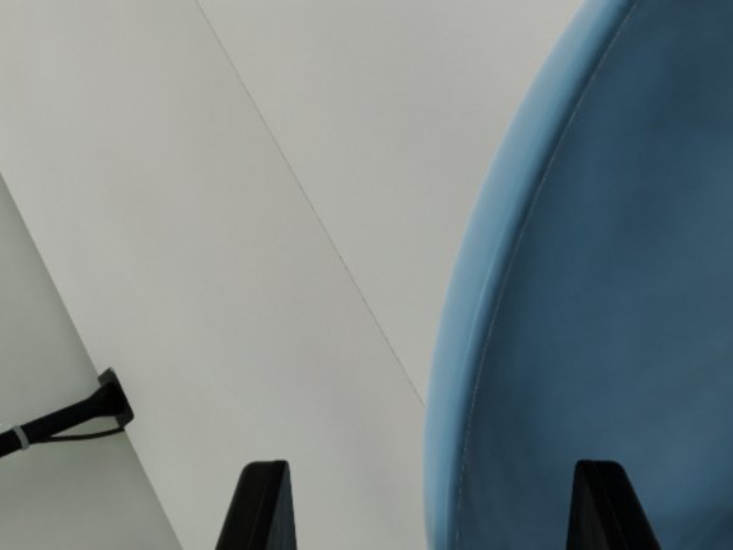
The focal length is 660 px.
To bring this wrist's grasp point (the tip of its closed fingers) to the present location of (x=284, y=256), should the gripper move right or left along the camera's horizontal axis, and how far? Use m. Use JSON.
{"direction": "left", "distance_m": 0.080}

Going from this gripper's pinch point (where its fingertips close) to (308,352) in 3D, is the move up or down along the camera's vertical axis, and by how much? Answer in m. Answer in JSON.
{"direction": "down", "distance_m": 0.032}

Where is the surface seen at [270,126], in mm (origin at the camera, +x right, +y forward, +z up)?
(-76, 529, 118)

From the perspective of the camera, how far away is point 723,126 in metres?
0.134

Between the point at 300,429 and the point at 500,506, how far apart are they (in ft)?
1.671

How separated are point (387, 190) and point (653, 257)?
331 millimetres

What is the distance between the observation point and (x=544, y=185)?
11.1 cm

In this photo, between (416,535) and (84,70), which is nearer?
(416,535)

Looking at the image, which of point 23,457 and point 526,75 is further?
point 23,457

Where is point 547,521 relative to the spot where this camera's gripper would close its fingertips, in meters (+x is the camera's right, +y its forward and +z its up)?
(0.030, 0.043, -0.019)

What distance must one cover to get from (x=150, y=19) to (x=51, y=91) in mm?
273

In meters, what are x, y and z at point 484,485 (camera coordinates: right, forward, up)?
(0.023, 0.125, -0.040)

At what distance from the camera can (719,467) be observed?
0.608 ft

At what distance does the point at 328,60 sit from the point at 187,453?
0.554 meters

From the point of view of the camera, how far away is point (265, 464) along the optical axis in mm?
94

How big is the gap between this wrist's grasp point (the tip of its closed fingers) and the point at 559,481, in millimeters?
52

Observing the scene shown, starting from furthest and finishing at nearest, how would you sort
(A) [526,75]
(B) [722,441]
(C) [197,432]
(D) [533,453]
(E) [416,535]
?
(C) [197,432]
(E) [416,535]
(A) [526,75]
(B) [722,441]
(D) [533,453]

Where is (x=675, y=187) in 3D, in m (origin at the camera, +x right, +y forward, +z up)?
(0.063, 0.130, 0.018)

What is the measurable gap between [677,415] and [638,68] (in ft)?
0.289

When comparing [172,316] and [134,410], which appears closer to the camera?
[172,316]

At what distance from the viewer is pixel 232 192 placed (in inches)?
23.42

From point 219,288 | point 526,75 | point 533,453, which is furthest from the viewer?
point 219,288

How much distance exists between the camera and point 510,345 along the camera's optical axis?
0.390 ft

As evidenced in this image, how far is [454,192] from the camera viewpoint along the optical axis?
0.415 metres

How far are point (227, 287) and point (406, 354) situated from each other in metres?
0.234

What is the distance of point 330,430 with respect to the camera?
58.8 centimetres

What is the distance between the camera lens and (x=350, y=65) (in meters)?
0.449
